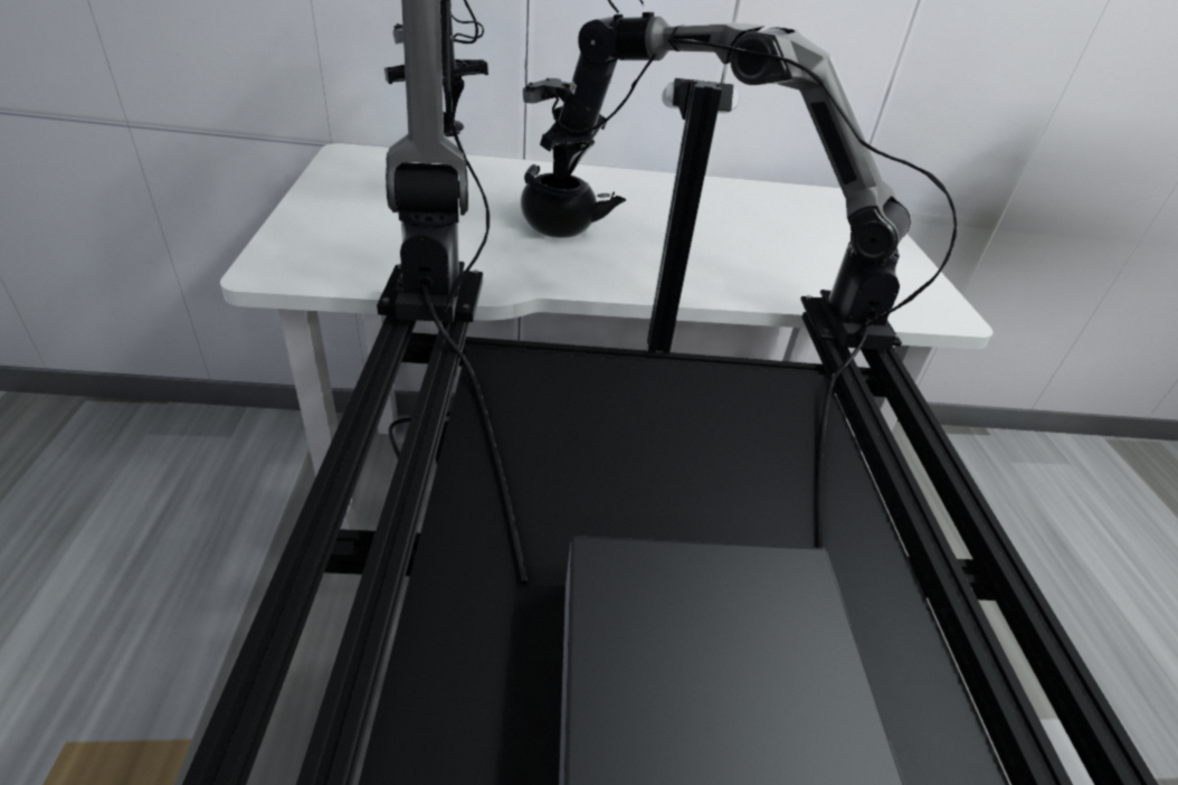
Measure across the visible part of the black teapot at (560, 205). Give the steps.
Real span ~ 14.8 cm
Edges: (520, 194), (603, 217)
Span in pixels = sqrt((603 - 520)**2 + (217 - 194)**2) = 86 px
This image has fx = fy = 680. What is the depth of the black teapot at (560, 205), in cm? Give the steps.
Distance from the camera = focal length * real span / span in pixels = 680 * 14.8 / 86 = 117.0 cm
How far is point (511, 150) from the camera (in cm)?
146.6
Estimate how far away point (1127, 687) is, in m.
1.485
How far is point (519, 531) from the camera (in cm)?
67.3
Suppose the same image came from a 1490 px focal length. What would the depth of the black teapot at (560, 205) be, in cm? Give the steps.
Distance from the camera = focal length * real span / span in pixels = 1490 * 14.8 / 86 = 256.4 cm
